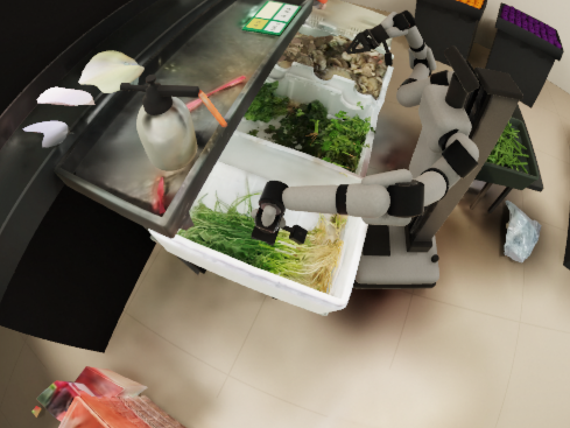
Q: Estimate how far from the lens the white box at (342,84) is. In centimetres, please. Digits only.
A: 110.7
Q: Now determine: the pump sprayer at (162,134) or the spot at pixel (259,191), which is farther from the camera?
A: spot at pixel (259,191)
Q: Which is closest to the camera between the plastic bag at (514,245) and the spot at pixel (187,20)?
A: spot at pixel (187,20)
